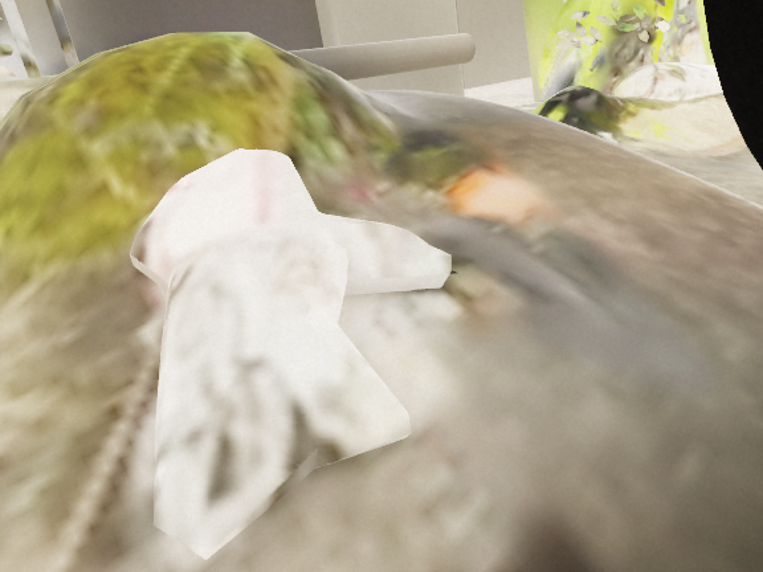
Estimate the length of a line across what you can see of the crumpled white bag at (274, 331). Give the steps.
Real size ~ 13.6 cm
Edges: (156, 527), (344, 217)
Size in pixels = sqrt((344 - 156)**2 + (527 - 217)**2) = 363 px
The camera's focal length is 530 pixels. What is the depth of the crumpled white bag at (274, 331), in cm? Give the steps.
Distance from the camera = focal length * real size / size in pixels = 530 * 13.6 / 363 = 19.9 cm
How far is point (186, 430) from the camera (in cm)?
18.1
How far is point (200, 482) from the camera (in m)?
0.17
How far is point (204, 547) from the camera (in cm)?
16.6
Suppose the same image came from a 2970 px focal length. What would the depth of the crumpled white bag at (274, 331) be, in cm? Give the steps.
Distance from the camera = focal length * real size / size in pixels = 2970 * 13.6 / 363 = 111.3 cm
